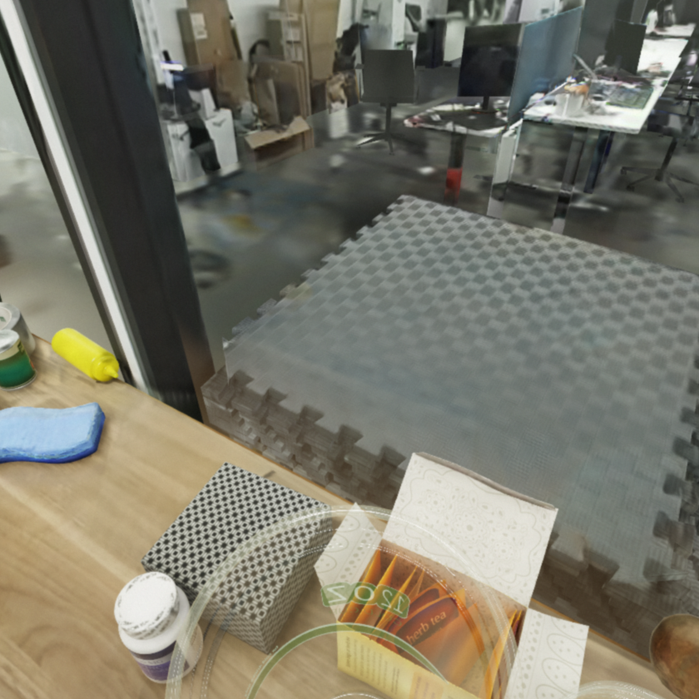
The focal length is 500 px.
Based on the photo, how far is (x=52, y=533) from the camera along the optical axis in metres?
0.467

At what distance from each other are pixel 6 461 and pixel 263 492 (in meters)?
0.303

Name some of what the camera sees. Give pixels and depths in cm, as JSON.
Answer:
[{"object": "blue sponge", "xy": [38, 434], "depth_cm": 53.1}, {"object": "yellow bottle", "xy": [81, 350], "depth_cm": 62.2}]

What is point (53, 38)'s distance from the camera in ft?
1.341

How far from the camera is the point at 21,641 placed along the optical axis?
1.292 ft

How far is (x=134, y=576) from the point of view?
0.435m

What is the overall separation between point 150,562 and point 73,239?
354 millimetres

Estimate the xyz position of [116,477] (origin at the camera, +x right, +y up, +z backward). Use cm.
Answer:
(-23.9, -13.2, -51.7)

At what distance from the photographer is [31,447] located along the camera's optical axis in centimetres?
51.8

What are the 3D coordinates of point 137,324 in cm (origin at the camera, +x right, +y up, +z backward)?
(-24.2, 2.7, -57.6)

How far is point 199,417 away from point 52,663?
14.70 inches

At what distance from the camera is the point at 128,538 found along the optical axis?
46.2 centimetres

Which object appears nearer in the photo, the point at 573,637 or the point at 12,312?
the point at 573,637

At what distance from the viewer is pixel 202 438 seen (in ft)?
1.827

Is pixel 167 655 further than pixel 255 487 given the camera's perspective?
No

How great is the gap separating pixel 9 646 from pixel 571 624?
0.417 m

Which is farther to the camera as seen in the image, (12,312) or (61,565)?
(12,312)

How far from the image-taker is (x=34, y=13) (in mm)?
393
